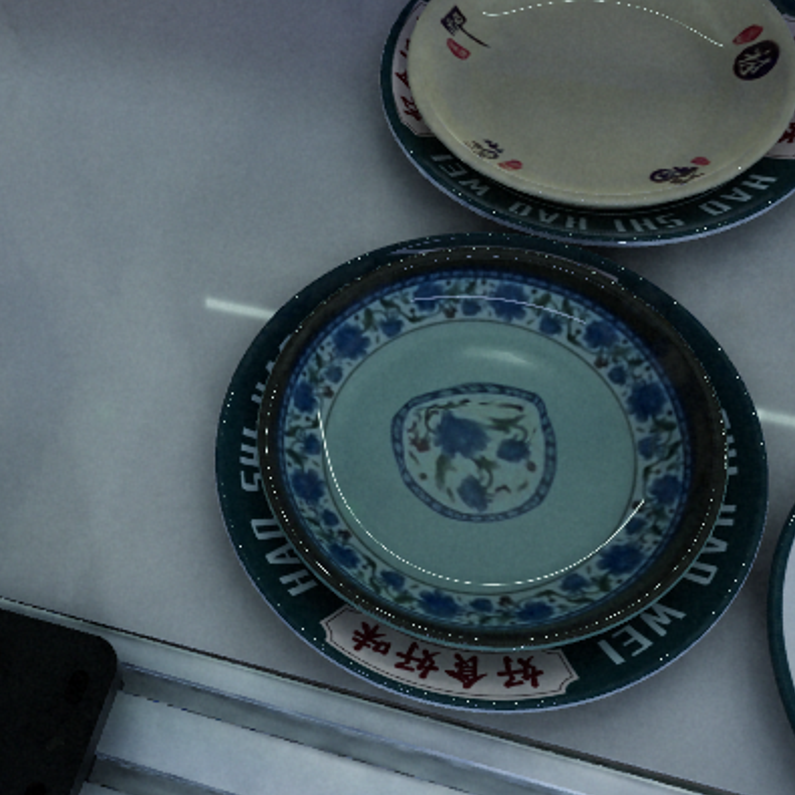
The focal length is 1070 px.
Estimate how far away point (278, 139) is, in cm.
46.3
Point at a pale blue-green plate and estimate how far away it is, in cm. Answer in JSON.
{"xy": [397, 405], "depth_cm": 37.9}
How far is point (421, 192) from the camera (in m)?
0.442
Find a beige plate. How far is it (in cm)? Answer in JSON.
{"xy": [665, 71], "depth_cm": 44.3}
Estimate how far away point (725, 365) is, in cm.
36.5
